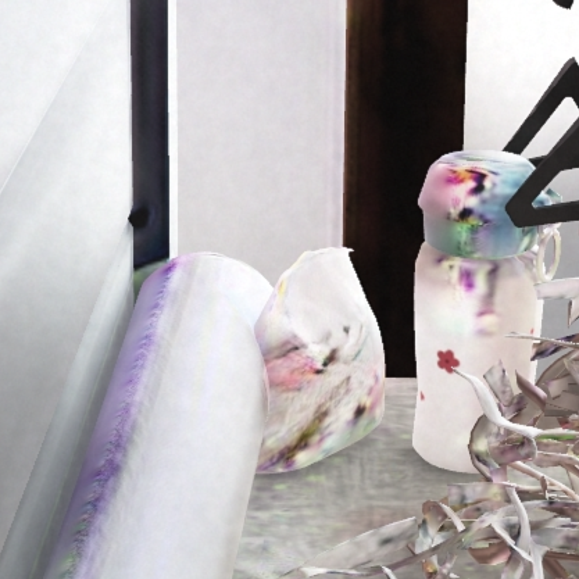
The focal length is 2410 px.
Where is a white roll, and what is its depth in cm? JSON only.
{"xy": [188, 393], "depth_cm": 130.0}
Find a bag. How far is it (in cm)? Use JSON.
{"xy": [308, 370], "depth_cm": 141.2}
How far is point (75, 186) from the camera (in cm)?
123.8
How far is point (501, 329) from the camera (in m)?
1.396
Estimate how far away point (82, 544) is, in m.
1.129
